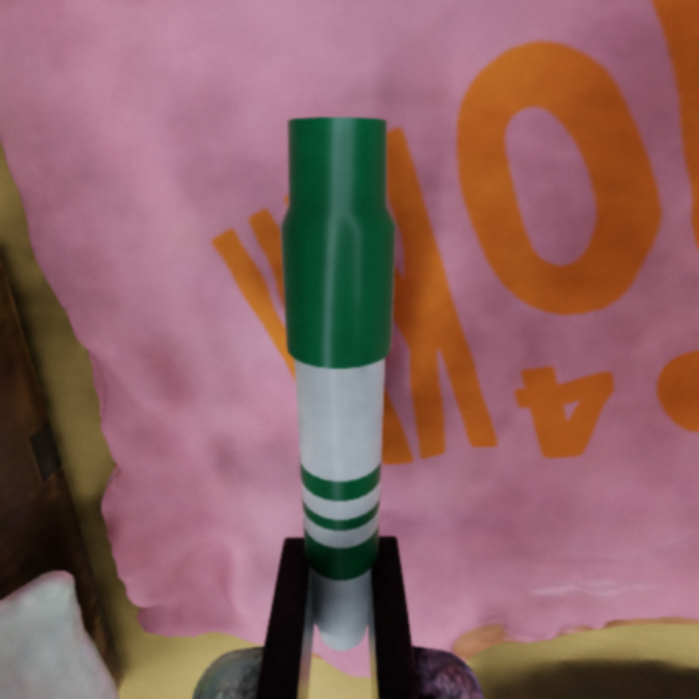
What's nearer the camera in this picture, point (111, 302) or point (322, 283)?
point (322, 283)

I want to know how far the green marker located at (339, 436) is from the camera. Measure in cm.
7.8

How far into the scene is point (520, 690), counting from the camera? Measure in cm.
20.9

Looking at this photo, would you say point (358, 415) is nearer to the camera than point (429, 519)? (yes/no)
Yes.

